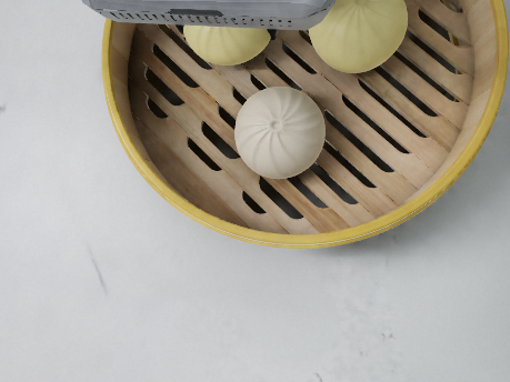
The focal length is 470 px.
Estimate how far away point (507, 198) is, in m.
0.290
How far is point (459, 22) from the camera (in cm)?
28.0
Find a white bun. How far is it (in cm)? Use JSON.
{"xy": [266, 146], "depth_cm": 25.3}
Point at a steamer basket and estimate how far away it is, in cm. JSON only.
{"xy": [442, 157], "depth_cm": 27.3}
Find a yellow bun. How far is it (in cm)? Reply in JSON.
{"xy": [359, 32], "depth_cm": 25.3}
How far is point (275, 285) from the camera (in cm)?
30.5
